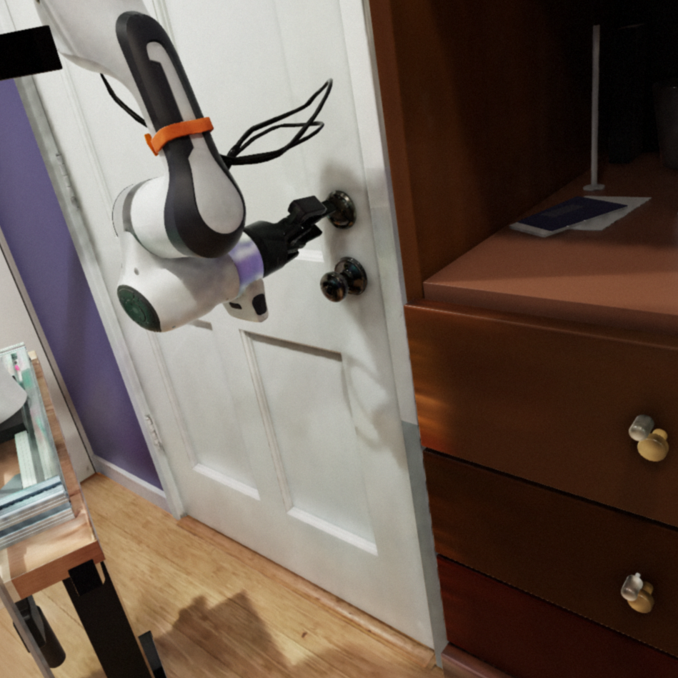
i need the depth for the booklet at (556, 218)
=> Maybe 0.505 m.
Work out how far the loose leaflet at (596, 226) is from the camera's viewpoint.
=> It's roughly 0.482 m from the lens.
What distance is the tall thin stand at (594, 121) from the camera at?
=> Roughly 0.552 m.
